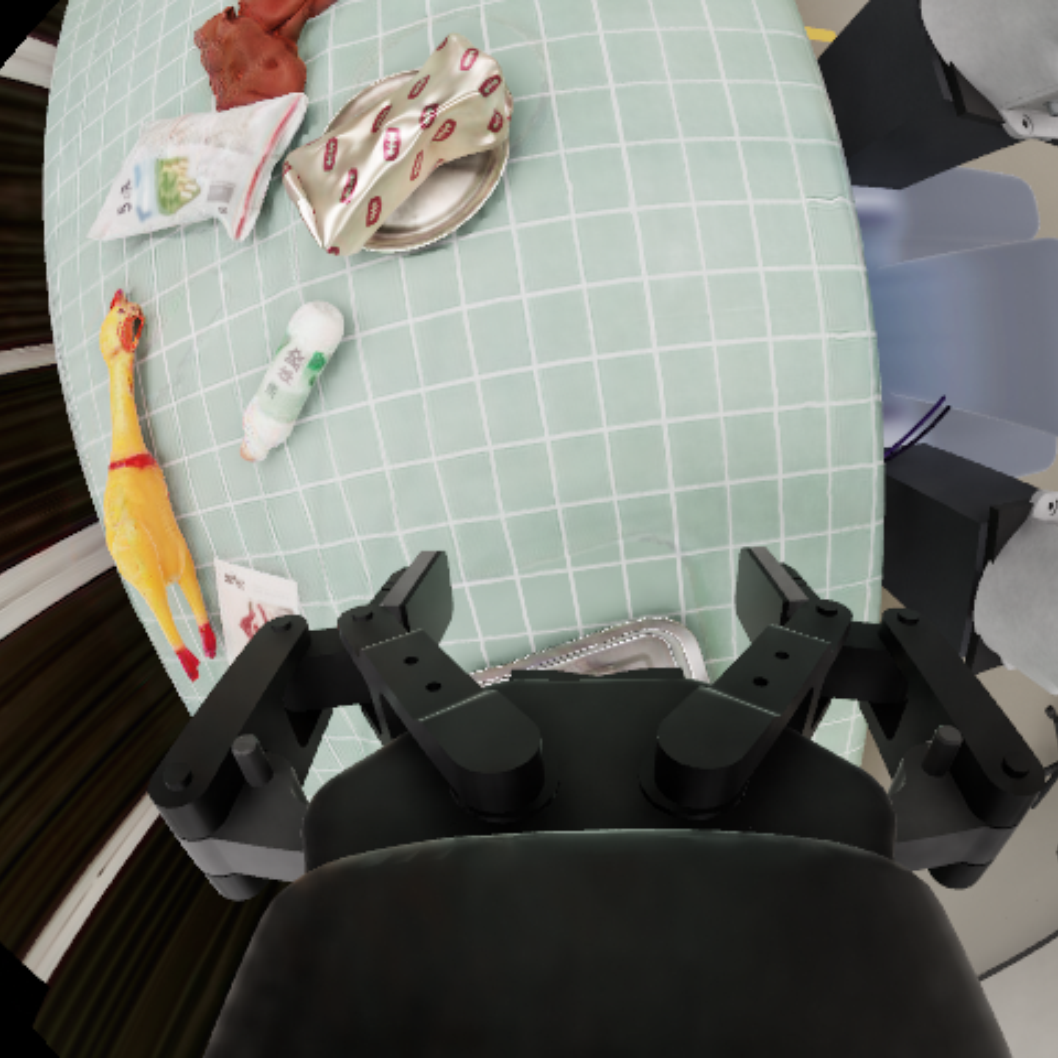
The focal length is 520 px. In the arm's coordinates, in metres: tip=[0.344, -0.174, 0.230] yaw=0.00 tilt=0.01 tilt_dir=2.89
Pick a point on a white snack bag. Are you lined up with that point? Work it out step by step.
White snack bag: at (232, 164)
Where the gripper would land: (593, 449)
Gap right in the image ~ -0.248 m
Gap up in the image ~ 0.226 m
Image right, in the arm's axes = (cos(yaw), sin(yaw)) = (cos(0.00), sin(0.00)) = (1.000, 0.000)
Image up, in the arm's axes = (-sin(yaw), cos(yaw)) = (0.000, 1.000)
Move = gap right * image right + gap up * image up = -0.248 * (1.000, 0.000) + 0.226 * (0.000, 1.000) = (-0.248, 0.226) m
Target = tip + move = (0.344, -0.174) + (-0.248, 0.226) = (0.096, 0.052) m
Length of the move = sqrt((-0.248)**2 + 0.226**2) = 0.336 m
Lined up (within 0.02 m)? 0.336 >= 0.02, so no
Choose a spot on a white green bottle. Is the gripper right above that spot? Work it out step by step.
White green bottle: at (298, 364)
Where the gripper would land: (593, 449)
Gap right in the image ~ -0.190 m
Gap up in the image ~ 0.070 m
Image right, in the arm's axes = (cos(yaw), sin(yaw)) = (cos(0.00), sin(0.00)) = (1.000, 0.000)
Image up, in the arm's axes = (-sin(yaw), cos(yaw)) = (0.000, 1.000)
Move = gap right * image right + gap up * image up = -0.190 * (1.000, 0.000) + 0.070 * (0.000, 1.000) = (-0.190, 0.070) m
Target = tip + move = (0.344, -0.174) + (-0.190, 0.070) = (0.154, -0.104) m
Length of the move = sqrt((-0.190)**2 + 0.070**2) = 0.202 m
Lined up (within 0.02 m)? 0.202 >= 0.02, so no
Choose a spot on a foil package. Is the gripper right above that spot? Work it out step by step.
Foil package: at (417, 124)
Where the gripper would land: (593, 449)
Gap right in the image ~ -0.094 m
Gap up in the image ~ 0.201 m
Image right, in the arm's axes = (cos(yaw), sin(yaw)) = (cos(0.00), sin(0.00)) = (1.000, 0.000)
Image up, in the arm's axes = (-sin(yaw), cos(yaw)) = (0.000, 1.000)
Move = gap right * image right + gap up * image up = -0.094 * (1.000, 0.000) + 0.201 * (0.000, 1.000) = (-0.094, 0.201) m
Target = tip + move = (0.344, -0.174) + (-0.094, 0.201) = (0.250, 0.027) m
Length of the move = sqrt((-0.094)**2 + 0.201**2) = 0.222 m
Lined up (within 0.02 m)? 0.222 >= 0.02, so no
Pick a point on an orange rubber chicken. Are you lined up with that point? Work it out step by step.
Orange rubber chicken: at (150, 556)
Where the gripper would land: (593, 449)
Gap right in the image ~ -0.339 m
Gap up in the image ~ -0.051 m
Image right, in the arm's axes = (cos(yaw), sin(yaw)) = (cos(0.00), sin(0.00)) = (1.000, 0.000)
Image up, in the arm's axes = (-sin(yaw), cos(yaw)) = (0.000, 1.000)
Move = gap right * image right + gap up * image up = -0.339 * (1.000, 0.000) + (-0.051) * (0.000, 1.000) = (-0.339, -0.051) m
Target = tip + move = (0.344, -0.174) + (-0.339, -0.051) = (0.005, -0.225) m
Length of the move = sqrt((-0.339)**2 + (-0.051)**2) = 0.343 m
Lined up (within 0.02 m)? 0.343 >= 0.02, so no
